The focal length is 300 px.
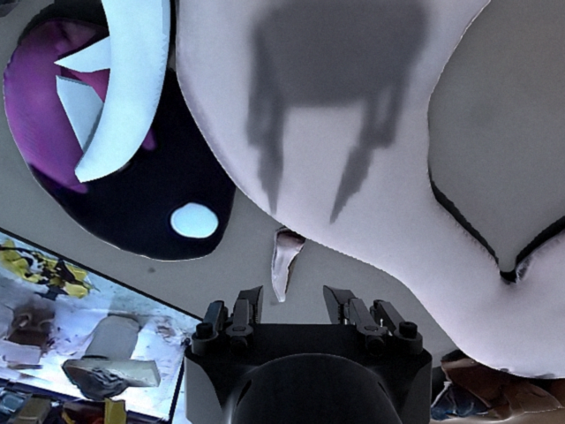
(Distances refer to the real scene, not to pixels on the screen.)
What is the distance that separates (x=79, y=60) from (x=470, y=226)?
1.091ft

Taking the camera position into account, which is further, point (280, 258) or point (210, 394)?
point (280, 258)

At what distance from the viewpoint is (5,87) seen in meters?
0.182

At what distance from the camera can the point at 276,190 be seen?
0.229 metres

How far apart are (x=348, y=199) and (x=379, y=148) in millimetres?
45

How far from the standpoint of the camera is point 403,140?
0.683ft

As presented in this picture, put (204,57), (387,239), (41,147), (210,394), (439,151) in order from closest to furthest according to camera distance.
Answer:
(210,394), (204,57), (41,147), (439,151), (387,239)

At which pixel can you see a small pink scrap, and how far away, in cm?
(287,261), 29.8 cm

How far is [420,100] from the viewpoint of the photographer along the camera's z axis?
0.198 m

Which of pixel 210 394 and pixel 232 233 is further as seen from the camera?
pixel 232 233

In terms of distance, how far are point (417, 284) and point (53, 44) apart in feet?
1.108

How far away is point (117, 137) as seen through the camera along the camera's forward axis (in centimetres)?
17.3

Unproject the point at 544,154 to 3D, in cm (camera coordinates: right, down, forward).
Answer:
(20.7, -4.6, 24.5)

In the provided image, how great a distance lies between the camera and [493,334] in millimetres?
353

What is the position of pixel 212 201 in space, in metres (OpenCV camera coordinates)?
(-0.057, -0.008, 0.245)

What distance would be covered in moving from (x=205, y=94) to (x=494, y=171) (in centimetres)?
23.6

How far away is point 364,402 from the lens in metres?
0.070

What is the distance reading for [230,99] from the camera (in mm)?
188
